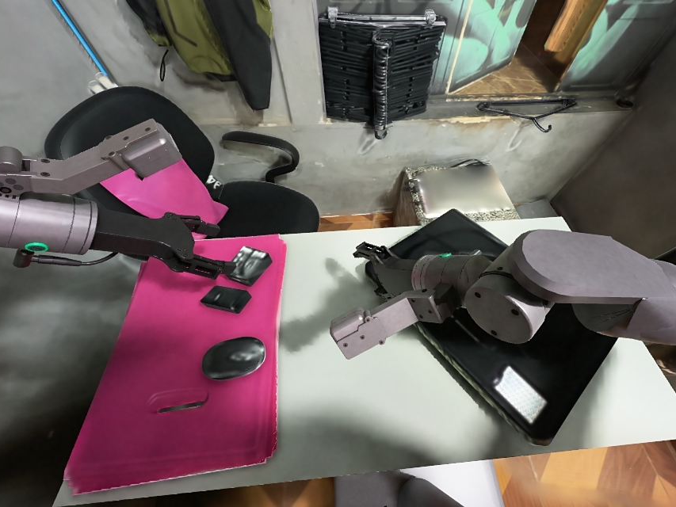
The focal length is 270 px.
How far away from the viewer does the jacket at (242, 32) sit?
745 mm
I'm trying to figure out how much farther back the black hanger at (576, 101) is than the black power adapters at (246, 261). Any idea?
511 mm
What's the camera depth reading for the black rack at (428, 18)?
800 mm
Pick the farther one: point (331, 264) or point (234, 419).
point (331, 264)
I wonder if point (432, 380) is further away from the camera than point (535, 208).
no
